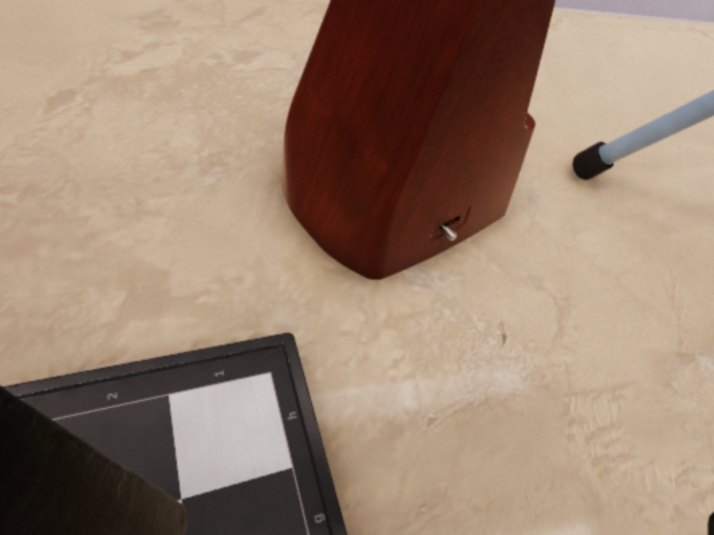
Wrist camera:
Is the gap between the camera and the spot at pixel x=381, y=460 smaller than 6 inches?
no
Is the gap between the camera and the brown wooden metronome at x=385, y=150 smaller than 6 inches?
no
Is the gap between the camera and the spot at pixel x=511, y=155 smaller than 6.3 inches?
no
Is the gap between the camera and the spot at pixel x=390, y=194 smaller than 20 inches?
yes
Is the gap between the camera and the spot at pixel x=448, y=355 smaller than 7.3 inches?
no
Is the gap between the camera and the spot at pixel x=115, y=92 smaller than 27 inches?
yes
